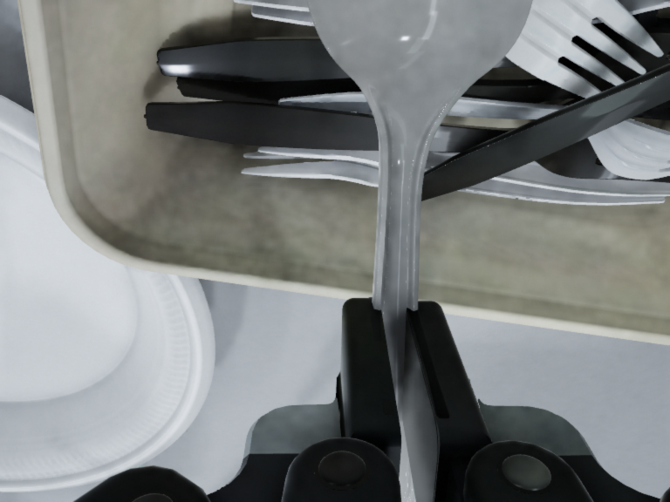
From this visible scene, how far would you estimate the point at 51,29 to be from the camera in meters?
0.121

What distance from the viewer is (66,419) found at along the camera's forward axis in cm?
27.1

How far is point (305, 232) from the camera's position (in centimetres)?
17.3

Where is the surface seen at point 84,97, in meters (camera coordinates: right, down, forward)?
(-0.063, -0.039, 0.139)

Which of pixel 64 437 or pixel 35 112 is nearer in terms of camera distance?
pixel 35 112

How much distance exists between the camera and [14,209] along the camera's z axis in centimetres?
20.4

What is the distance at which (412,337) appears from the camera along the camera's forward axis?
89 millimetres

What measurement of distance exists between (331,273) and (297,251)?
0.50 inches

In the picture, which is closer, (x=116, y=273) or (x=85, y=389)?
(x=116, y=273)

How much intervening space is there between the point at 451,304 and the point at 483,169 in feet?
0.138

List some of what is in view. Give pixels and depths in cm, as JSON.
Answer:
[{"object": "black plastic utensil", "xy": [304, 133], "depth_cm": 16.2}, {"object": "white plastic fork", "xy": [547, 37], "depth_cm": 14.3}]

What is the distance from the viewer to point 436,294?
0.559 ft

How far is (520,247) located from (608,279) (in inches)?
1.25

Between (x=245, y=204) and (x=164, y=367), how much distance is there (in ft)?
0.322

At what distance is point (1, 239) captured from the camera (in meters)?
0.213

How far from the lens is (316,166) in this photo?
0.171 meters

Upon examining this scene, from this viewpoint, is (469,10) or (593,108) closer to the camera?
(469,10)

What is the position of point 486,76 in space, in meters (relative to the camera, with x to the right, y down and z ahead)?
(0.047, -0.055, 0.174)
